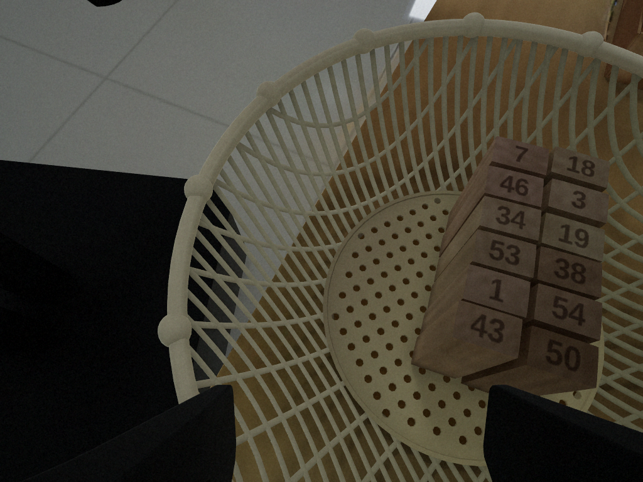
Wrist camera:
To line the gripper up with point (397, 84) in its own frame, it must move 77 millimeters up.
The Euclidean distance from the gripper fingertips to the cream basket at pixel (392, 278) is 142 millimeters.
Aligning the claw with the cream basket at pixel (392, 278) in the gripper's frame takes 30 millimeters right and 21 millimeters down.
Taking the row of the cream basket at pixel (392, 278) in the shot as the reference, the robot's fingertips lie below it.
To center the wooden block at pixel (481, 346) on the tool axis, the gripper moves 45 millimeters right and 17 millimeters down.
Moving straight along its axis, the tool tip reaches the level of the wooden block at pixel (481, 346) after 57 millimeters.
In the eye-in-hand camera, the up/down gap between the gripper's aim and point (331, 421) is 67 millimeters down.
